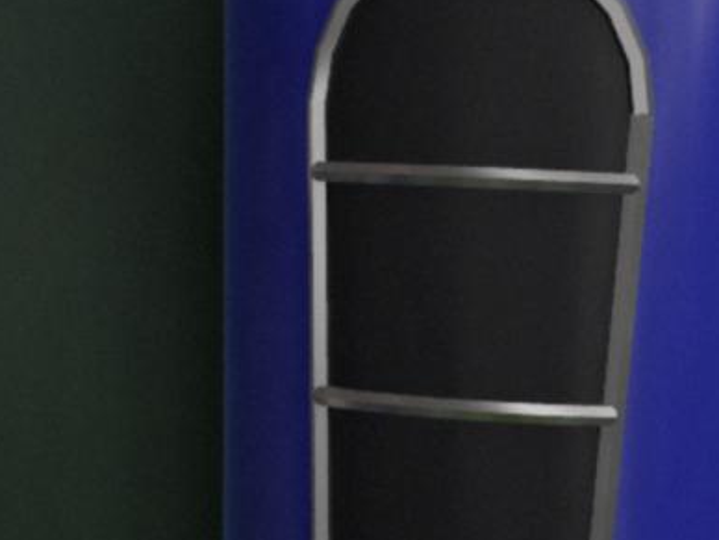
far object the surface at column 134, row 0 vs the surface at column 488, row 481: surface at column 134, row 0
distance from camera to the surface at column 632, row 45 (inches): 3.2
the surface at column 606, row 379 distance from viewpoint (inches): 3.3
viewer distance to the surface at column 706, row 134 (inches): 3.3
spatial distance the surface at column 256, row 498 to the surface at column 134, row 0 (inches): 1.9
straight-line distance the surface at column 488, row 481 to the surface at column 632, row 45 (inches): 1.0
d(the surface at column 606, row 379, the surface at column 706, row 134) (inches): 0.6
